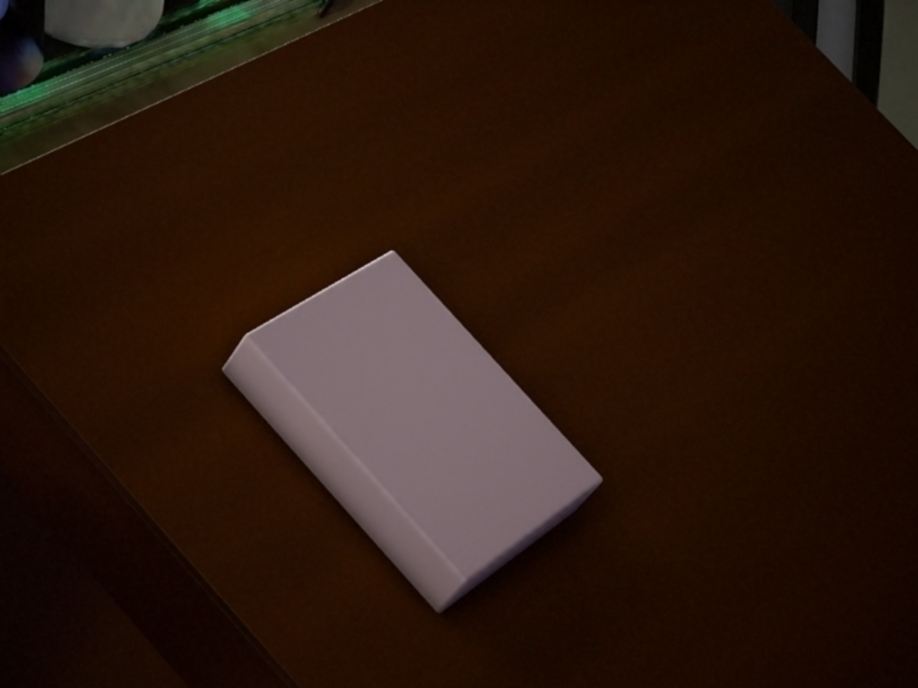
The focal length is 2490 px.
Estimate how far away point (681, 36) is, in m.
0.871
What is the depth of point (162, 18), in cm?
180.4
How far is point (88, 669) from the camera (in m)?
0.685
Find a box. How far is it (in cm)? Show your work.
Position in the image: (340, 406)
Edge pixels: (303, 301), (523, 549)
Size in the image = √((523 − 303)² + (549 − 301)²) = 332 px
Real size ≈ 9.2 cm
Depth = focal length × real size / size in the image = 2490 × 9.2 / 332 = 69.0 cm
